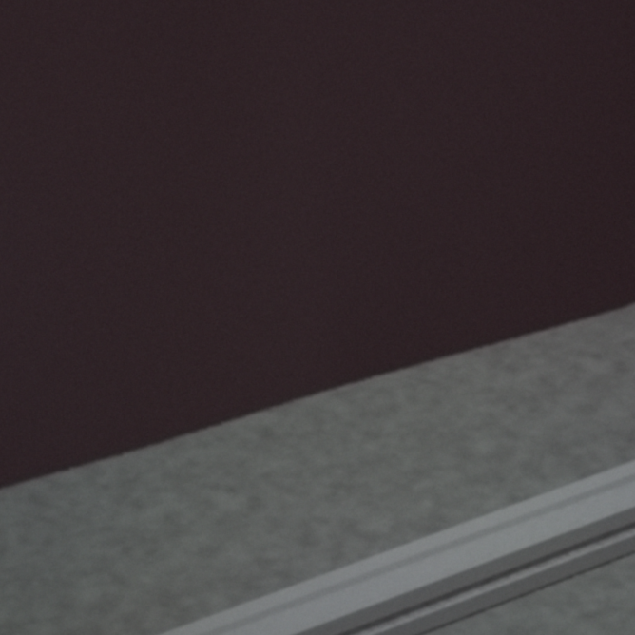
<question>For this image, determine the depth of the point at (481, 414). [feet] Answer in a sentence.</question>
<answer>The scene depth at the point at (481, 414) is 5.5 ft.</answer>
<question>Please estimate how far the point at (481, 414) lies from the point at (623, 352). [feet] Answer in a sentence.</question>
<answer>A straight line from the point at (481, 414) to the point at (623, 352) would be 0.4 ft long.</answer>
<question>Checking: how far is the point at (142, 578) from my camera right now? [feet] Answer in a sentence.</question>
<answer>The point at (142, 578) appears at a camera distance of 5.1 ft.</answer>
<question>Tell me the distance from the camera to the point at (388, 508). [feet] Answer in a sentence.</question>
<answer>From the viewpoint of this photo, the point at (388, 508) is 5.2 ft away.</answer>
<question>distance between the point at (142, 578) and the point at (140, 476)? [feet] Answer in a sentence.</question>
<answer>A string stretched from the point at (142, 578) to the point at (140, 476) would measure 0.4 ft.</answer>
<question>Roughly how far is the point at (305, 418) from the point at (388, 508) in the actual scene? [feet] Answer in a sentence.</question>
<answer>distance from the point at (305, 418) to the point at (388, 508) is roughly 0.4 ft</answer>
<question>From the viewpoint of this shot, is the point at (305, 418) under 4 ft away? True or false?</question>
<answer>false</answer>
